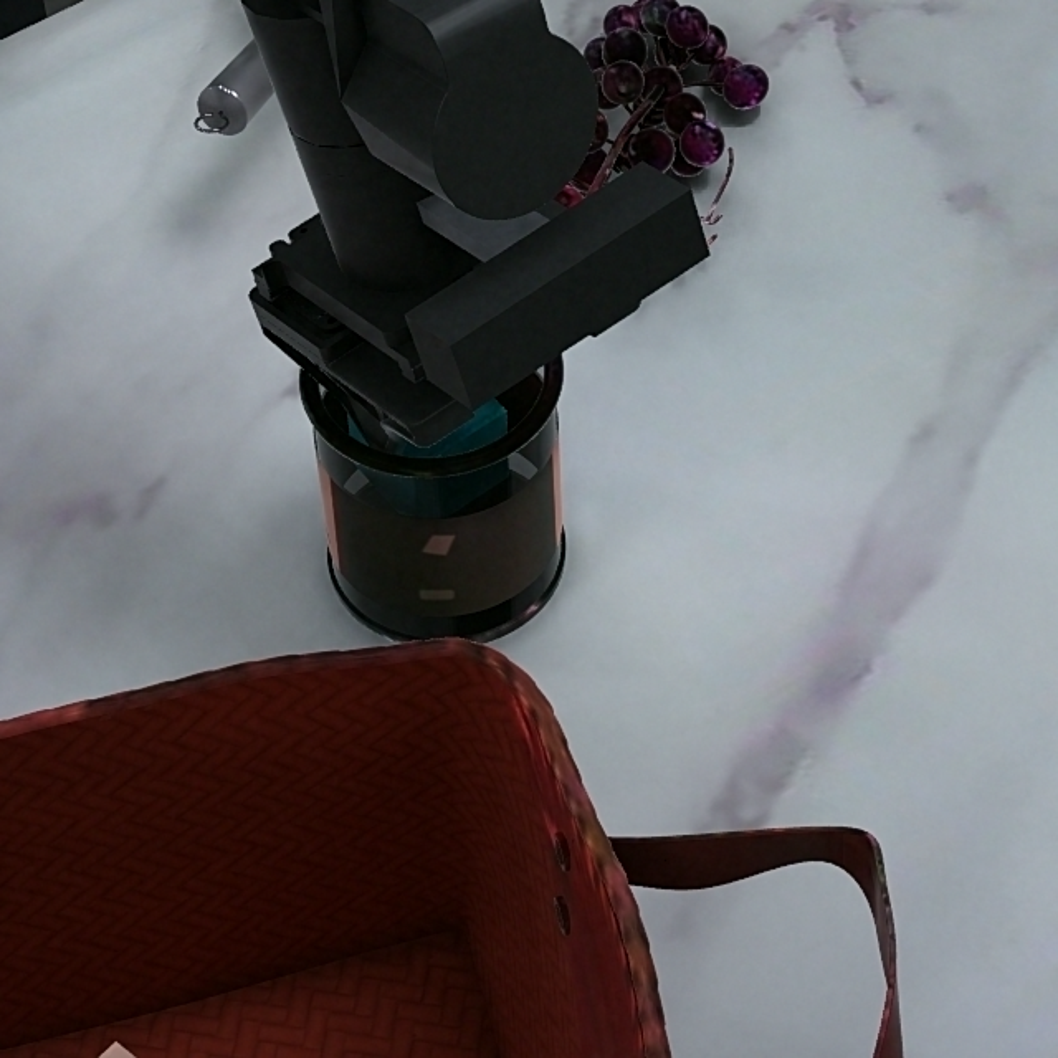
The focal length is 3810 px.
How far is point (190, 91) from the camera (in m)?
1.51
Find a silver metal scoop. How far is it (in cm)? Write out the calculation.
Pixel: (235, 103)
Endpoints: (217, 76), (257, 113)
Span in pixels = sqrt((257 - 217)**2 + (113 - 76)**2) = 54 px
Physical span ~ 2.0 cm
Distance from the camera = focal length * physical span / span in pixels = 3810 * 2.0 / 54 = 141.1 cm
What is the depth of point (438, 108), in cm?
107.2
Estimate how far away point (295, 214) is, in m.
1.47
